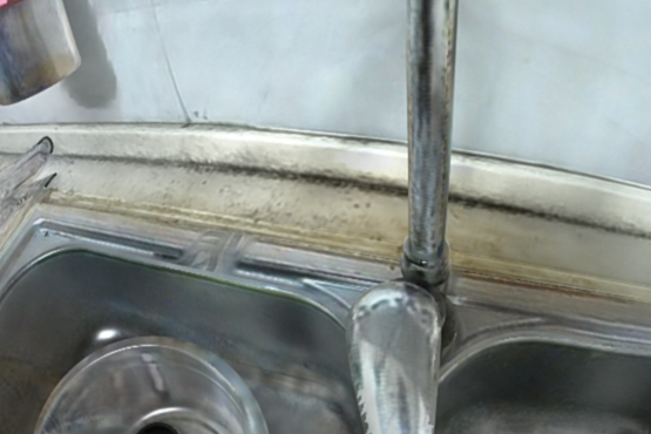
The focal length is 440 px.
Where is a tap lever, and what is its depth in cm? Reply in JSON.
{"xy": [388, 329], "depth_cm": 21.8}
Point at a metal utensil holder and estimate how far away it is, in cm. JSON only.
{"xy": [27, 38], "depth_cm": 23.9}
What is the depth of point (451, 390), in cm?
33.0
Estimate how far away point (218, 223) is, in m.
0.363
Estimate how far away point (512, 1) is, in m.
0.250
